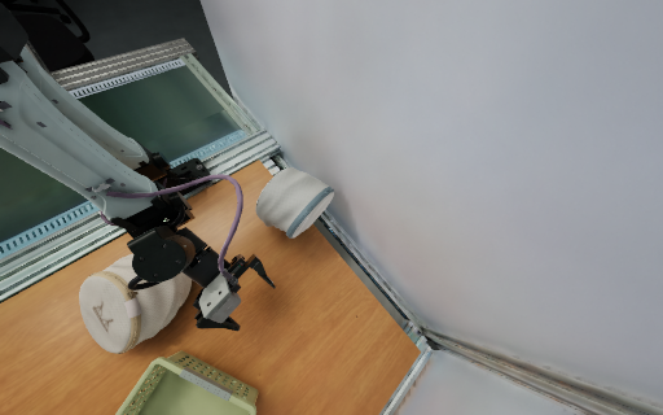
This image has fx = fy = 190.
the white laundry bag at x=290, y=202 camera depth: 409 mm
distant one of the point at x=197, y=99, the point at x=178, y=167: The point at x=197, y=99
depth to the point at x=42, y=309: 401 mm
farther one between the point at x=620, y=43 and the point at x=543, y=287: The point at x=543, y=287
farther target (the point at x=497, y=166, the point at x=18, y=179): The point at x=18, y=179
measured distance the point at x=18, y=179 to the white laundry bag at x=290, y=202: 703 mm
